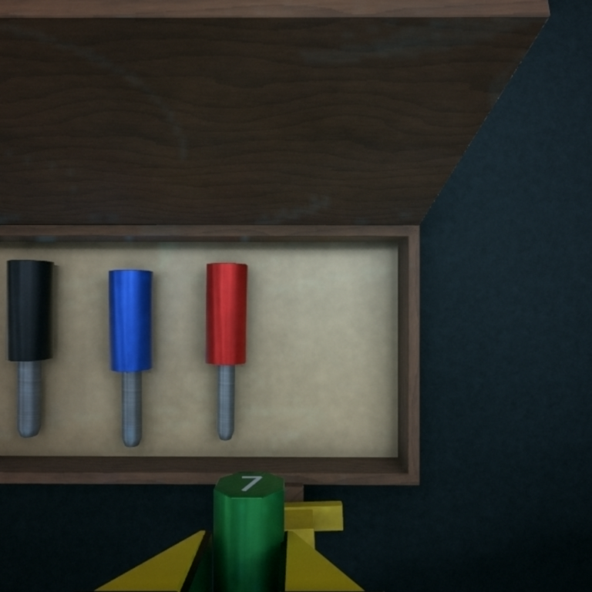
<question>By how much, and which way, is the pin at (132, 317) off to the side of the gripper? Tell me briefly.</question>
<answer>My estimate is 6.0 cm to the left.</answer>
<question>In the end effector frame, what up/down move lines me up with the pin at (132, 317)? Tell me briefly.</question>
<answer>You need 6.0 cm up.</answer>
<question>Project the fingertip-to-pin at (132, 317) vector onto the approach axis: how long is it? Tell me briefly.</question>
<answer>Looks like 7.8 cm.</answer>
